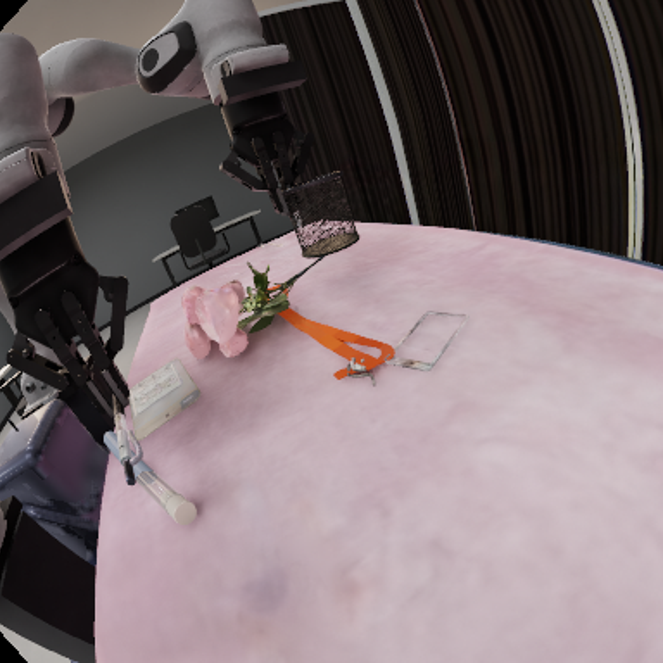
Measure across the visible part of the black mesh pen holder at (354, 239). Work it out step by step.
Physical size: about 7.5 cm
Edges: (293, 225), (349, 207)
Apparent size = sqrt((349 - 293)^2 + (225 - 207)^2) = 59 px
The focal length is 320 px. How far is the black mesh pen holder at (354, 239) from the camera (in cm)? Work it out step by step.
Distance = focal length * physical size / apparent size = 320 * 7.5 / 59 = 40.7 cm
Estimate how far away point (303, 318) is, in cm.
44.4
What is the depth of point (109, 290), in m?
0.20
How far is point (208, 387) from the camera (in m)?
0.36
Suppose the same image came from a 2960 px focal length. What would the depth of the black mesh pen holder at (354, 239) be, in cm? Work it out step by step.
Distance = focal length * physical size / apparent size = 2960 * 7.5 / 59 = 376.3 cm
